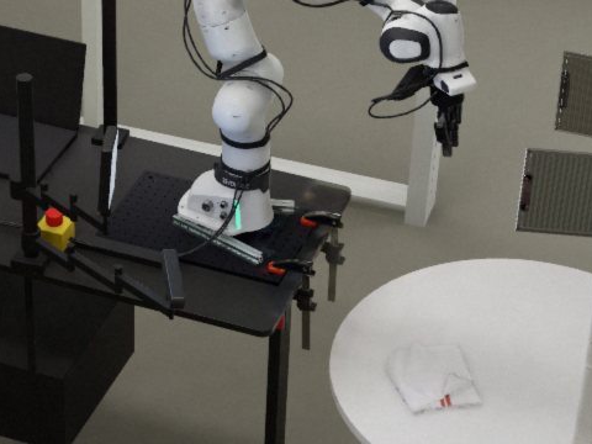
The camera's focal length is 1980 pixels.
Given the surface at (x=138, y=338) and the surface at (x=107, y=54), return the one farther from the camera.
The surface at (x=138, y=338).

Compute the depth of the white cloth at (x=421, y=365) in camera coordinates. Answer in feet. Roughly is fine.
15 ft.

what is distance of the surface at (x=439, y=352) to the camera
Answer in feet. Roughly is fine.
15 ft.

